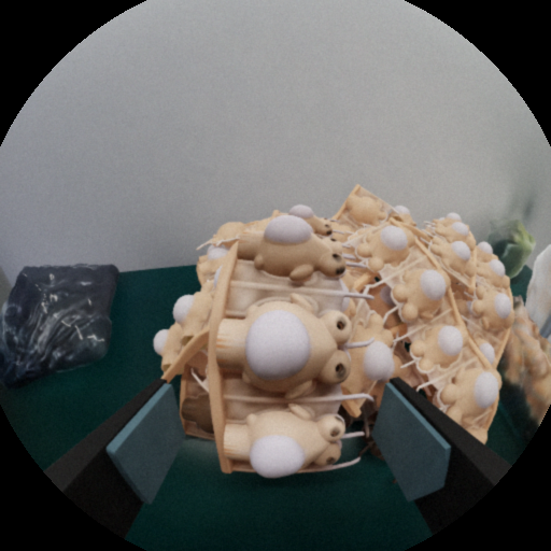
From where this photo was taken, how far away is point (485, 273)?
(1) 22.2 centimeters
(2) 11.6 centimeters
2

From where this photo was taken, how far away is the dark plastic bag near (54, 312)?
(1) 9.6 centimeters
(2) 13.7 centimeters
2

From where this photo was taken, how far away is the peach figurine near (279, 252)?
(1) 7.6 centimeters
(2) 20.5 centimeters
(3) 12.5 centimeters
1

From where this photo was taken, how far away is point (368, 412)?
(1) 10.7 centimeters
(2) 5.3 centimeters
1

From where this photo was taken, how far away is point (507, 280)?
(1) 7.4 centimeters
(2) 10.4 centimeters
2

From where this photo was taken, how far away is point (429, 318)?
(1) 10.5 centimeters
(2) 15.0 centimeters
(3) 21.6 centimeters
1

I'd like the distance from the camera to point (254, 286).
(1) 7.7 centimeters
(2) 27.0 centimeters
(3) 14.4 centimeters
(4) 50.5 centimeters
1

Depth estimate for point (333, 296), please.
(1) 2.8 centimeters
(2) 4.6 centimeters
(3) 12.2 centimeters
(4) 7.5 centimeters
4

